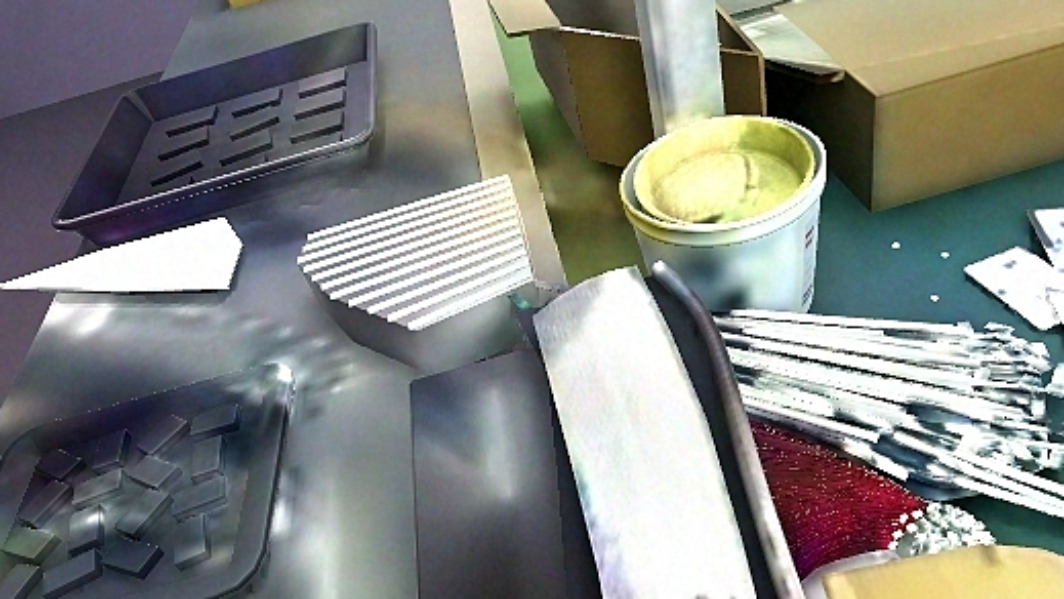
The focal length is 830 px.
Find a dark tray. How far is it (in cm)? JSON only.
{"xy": [212, 115], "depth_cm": 101.9}
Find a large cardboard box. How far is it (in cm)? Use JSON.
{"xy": [978, 60], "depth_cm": 56.0}
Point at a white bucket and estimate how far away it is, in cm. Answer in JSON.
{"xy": [763, 259], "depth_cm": 49.5}
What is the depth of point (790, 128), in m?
0.53
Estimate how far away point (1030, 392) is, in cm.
46.6
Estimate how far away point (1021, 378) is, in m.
0.46
